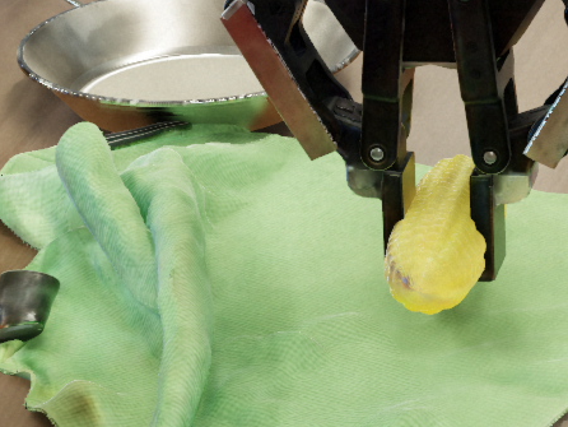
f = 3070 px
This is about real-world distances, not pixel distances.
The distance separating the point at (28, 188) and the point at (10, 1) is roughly 25.9 centimetres.
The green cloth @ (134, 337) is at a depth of 101.3 centimetres.
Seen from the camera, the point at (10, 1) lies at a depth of 134.5 centimetres.
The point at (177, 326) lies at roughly 94.7 centimetres from the camera.
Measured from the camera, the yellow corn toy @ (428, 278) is 96.7 centimetres away.
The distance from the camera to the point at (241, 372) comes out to 97.9 centimetres.
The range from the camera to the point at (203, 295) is 97.8 centimetres.
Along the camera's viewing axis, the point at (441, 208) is 99.2 centimetres out.
